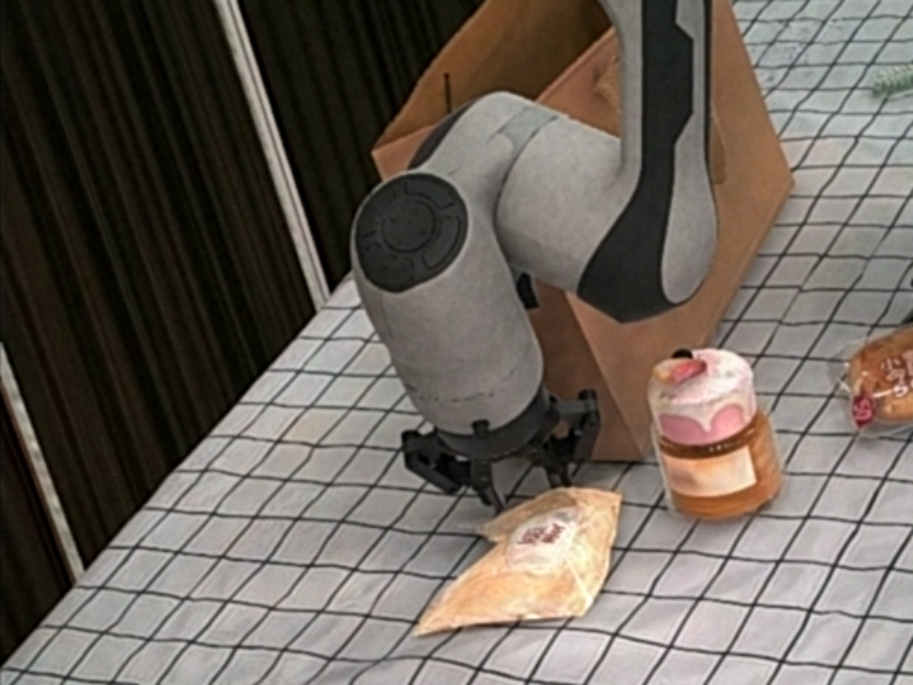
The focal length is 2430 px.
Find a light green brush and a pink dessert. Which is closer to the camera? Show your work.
Light green brush: at (900, 83), depth ≈ 211.8 cm
Pink dessert: at (693, 396), depth ≈ 157.3 cm
Depths: 157.3 < 211.8
Closer: pink dessert
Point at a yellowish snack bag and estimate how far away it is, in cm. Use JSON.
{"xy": [560, 527], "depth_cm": 161.3}
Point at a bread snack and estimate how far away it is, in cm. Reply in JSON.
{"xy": [880, 388], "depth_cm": 163.9}
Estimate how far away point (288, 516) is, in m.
1.762
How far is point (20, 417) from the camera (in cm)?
200.1
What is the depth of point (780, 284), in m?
1.880
